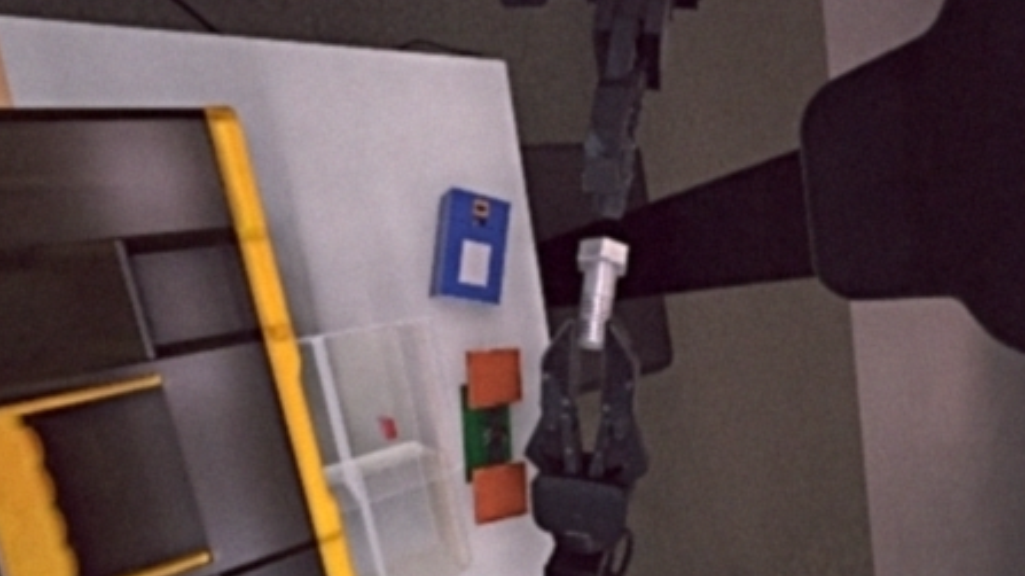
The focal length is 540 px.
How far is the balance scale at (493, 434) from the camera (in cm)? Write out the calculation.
Actual size ≈ 22.0 cm
Opposite edges: (489, 349), (498, 520)
Size in pixels = √((498 − 489)² + (520 − 349)²) = 171 px
Depth = focal length × actual size / size in pixels = 540 × 22.0 / 171 = 69.5 cm
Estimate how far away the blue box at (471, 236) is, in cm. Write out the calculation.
Actual size ≈ 13.5 cm
Opposite edges: (464, 302), (476, 192)
Size in pixels = √((476 − 464)² + (302 − 192)²) = 111 px
Depth = focal length × actual size / size in pixels = 540 × 13.5 / 111 = 65.7 cm
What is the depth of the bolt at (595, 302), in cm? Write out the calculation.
Actual size ≈ 6.5 cm
Opposite edges: (589, 348), (602, 262)
Size in pixels = √((602 − 589)² + (348 − 262)²) = 87 px
Depth = focal length × actual size / size in pixels = 540 × 6.5 / 87 = 40.3 cm
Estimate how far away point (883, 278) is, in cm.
40.0
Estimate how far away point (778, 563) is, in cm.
195.3
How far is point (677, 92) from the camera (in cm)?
167.1
